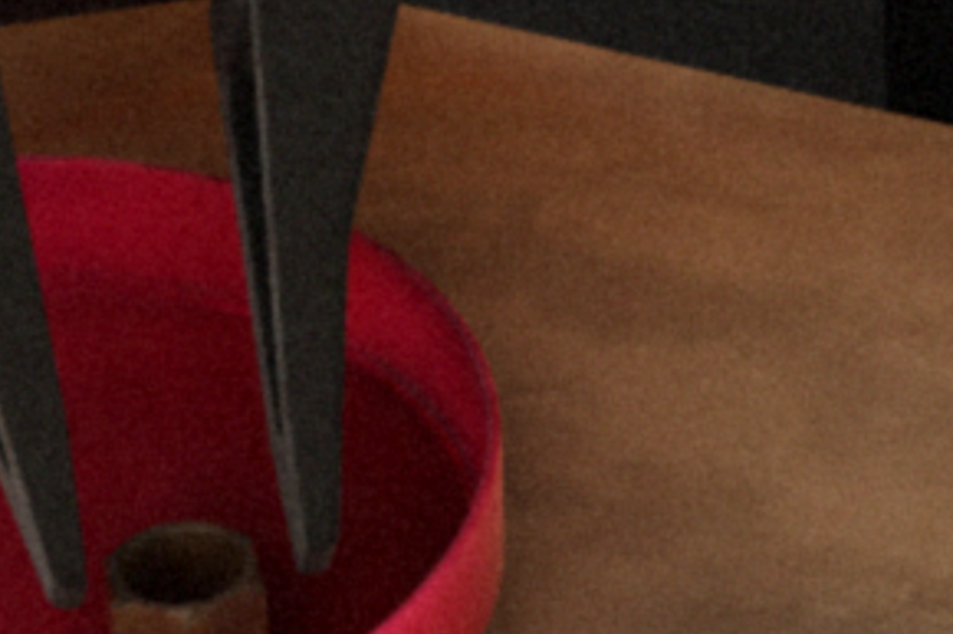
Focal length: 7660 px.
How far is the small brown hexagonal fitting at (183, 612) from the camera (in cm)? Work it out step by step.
Actual size ≈ 1.7 cm
Edges: (105, 620), (265, 604)
Size in the image = sqrt((265 - 105)^2 + (620 - 604)^2) = 161 px
Distance = focal length * actual size / size in the image = 7660 * 1.7 / 161 = 80.9 cm
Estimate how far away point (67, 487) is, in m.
0.816
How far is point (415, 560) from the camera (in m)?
0.848
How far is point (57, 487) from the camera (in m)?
0.816
